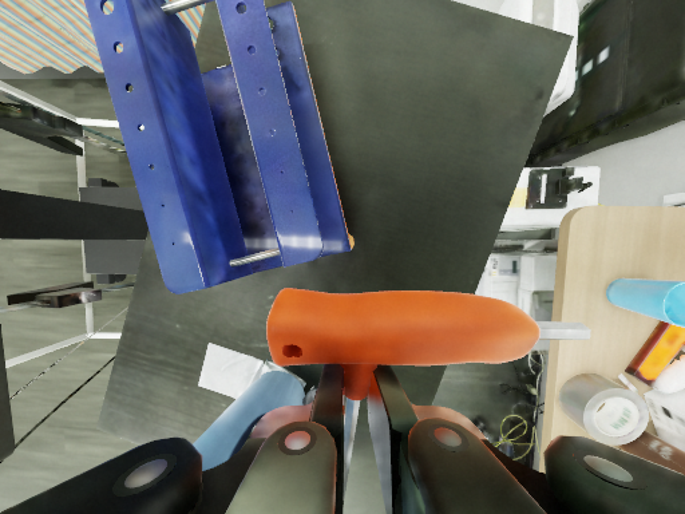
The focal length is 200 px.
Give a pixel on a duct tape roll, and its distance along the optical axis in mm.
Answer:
(612, 422), 404 mm

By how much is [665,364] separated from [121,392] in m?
0.907

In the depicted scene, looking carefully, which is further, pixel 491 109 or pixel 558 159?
pixel 558 159

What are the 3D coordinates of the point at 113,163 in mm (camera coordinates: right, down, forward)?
(-1384, -561, 1200)

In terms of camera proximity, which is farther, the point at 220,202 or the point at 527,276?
the point at 527,276

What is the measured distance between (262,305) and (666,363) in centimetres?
77.8

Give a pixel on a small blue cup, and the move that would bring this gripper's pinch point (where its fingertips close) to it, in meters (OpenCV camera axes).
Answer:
(658, 297), offset (0.529, 0.021, 0.262)

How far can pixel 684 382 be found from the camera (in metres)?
0.378

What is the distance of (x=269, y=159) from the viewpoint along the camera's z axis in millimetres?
106

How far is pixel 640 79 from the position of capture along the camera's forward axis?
0.600 m

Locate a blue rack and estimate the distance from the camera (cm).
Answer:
[204, 135], 13.9 cm

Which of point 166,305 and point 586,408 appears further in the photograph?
point 586,408

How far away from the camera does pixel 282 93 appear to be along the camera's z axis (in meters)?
0.104

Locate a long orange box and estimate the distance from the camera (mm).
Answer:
(649, 372), 404 mm

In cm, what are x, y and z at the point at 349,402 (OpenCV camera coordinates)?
(0.3, 5.3, 7.3)

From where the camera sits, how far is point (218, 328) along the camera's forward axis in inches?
7.82

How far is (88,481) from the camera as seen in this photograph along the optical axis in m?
0.025

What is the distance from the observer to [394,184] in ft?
0.597

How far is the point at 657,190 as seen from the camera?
72.1cm

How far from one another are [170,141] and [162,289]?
0.157m

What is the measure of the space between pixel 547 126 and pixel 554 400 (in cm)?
107.6
